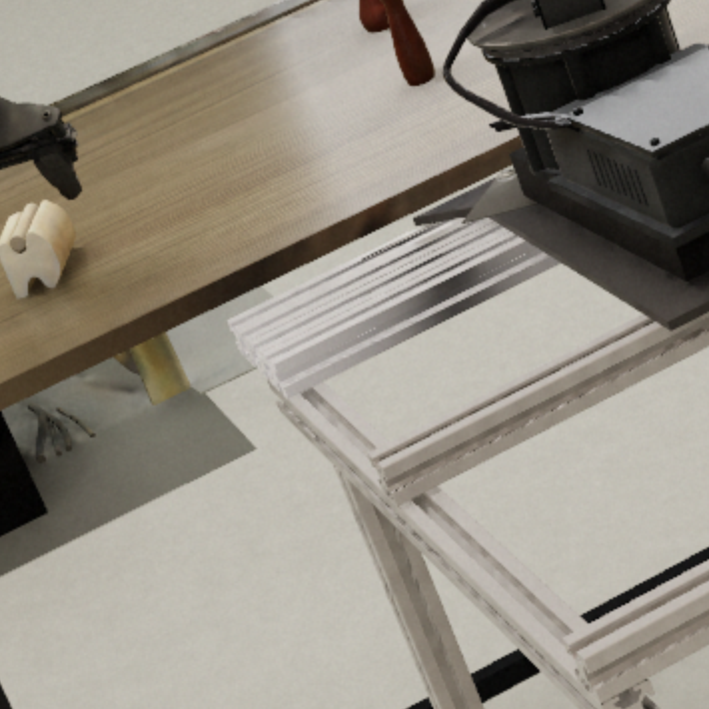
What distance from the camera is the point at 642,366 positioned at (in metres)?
1.114

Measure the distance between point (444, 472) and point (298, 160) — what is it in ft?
1.307

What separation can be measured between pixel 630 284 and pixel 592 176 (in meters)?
0.056

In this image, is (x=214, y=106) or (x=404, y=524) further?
(x=214, y=106)

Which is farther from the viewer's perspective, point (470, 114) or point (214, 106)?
point (214, 106)

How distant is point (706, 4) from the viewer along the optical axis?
144.6cm

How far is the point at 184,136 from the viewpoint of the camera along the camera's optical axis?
1.568 m

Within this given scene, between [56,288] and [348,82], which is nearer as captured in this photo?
[56,288]

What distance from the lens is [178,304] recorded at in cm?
132.9

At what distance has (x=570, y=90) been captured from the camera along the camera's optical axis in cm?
119.9

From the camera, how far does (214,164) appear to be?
59.08 inches

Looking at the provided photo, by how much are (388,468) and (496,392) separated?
6.2cm

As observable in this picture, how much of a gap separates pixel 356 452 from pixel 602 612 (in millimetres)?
967

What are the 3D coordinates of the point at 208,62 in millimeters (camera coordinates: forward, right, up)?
(1692, -96, 192)

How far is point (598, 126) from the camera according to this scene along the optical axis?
45.11 inches

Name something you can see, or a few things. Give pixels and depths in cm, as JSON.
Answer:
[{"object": "grooved wooden block", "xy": [54, 228], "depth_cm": 141.8}]

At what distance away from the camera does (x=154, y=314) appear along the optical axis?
1327 millimetres

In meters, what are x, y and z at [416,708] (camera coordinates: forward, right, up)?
(2.060, 0.050, -0.283)
